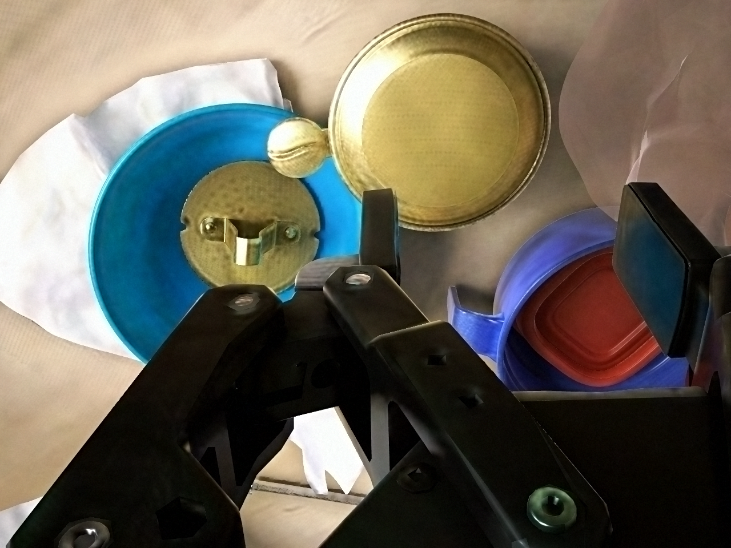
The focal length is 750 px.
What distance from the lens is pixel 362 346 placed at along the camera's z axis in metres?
0.109

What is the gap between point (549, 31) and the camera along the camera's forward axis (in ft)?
0.982

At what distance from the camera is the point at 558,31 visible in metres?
0.299

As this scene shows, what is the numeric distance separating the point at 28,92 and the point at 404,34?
0.170 meters

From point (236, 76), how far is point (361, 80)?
7.9cm

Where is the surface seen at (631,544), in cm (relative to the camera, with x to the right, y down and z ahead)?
(2.8, 2.9, 7.9)

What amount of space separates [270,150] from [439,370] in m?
0.178

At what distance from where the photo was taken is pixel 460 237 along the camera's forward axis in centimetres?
33.7

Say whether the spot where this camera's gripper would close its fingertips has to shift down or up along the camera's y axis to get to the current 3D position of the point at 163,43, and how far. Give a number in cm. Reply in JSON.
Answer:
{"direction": "up", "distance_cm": 8.1}

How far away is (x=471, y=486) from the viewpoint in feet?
0.262

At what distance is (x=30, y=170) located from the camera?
1.048 feet

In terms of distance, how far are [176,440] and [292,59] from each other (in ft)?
0.789

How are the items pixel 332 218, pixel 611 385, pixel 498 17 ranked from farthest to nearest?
1. pixel 611 385
2. pixel 332 218
3. pixel 498 17

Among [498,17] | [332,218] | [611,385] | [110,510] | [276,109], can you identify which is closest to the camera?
[110,510]

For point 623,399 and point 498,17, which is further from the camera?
point 498,17

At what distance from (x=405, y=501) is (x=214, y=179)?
0.800ft

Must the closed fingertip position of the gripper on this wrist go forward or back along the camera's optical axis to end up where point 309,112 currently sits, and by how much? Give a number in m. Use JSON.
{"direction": "forward", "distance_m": 0.143}

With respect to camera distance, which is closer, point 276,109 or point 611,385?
point 276,109

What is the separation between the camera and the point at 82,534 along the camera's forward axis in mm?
79

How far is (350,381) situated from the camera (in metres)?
0.126

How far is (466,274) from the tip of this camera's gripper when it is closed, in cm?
17.4

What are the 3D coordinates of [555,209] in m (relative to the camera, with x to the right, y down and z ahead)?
(0.084, -0.029, 0.331)

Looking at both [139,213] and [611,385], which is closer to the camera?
[139,213]

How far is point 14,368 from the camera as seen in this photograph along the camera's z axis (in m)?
0.371

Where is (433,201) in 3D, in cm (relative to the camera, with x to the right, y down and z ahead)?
(2.3, -2.5, 25.7)

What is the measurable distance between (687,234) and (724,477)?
0.212ft

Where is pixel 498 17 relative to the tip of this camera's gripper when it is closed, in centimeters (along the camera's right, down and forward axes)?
(2.2, -9.0, 12.6)
